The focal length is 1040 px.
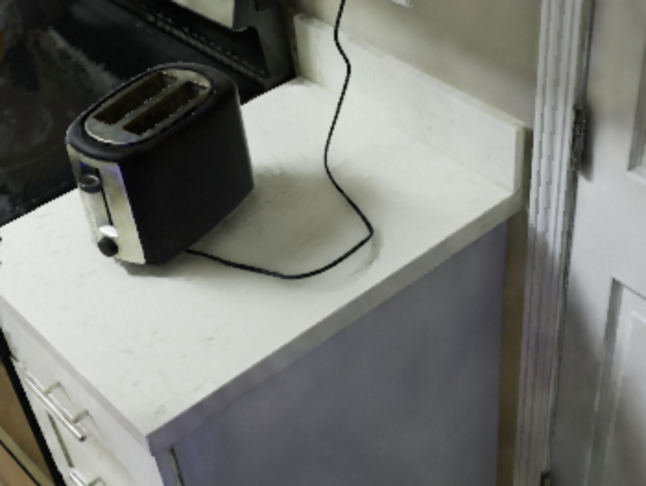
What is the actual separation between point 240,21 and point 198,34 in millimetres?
229

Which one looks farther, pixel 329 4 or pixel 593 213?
pixel 329 4

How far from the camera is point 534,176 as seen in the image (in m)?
1.452

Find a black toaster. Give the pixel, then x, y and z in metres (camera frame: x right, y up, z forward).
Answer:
(131, 196), at (-0.243, 0.058, 1.349)

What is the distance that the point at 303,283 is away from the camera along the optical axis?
1.391 metres

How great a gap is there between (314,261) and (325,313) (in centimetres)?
10.5

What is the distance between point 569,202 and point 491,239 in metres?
0.163

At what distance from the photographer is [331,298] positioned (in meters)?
1.363

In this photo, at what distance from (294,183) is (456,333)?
0.349 metres

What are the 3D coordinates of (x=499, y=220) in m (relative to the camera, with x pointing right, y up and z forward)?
(0.257, 0.032, 1.509)

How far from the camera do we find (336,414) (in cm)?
150.4

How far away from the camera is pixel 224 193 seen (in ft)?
4.795

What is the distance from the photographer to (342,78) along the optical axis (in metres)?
1.705

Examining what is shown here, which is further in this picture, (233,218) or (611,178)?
(233,218)

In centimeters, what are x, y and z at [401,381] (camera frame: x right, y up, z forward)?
(12.0, -21.2, 158.3)

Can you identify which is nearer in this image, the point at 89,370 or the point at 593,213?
the point at 89,370

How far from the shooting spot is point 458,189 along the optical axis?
4.989ft

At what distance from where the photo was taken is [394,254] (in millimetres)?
1421
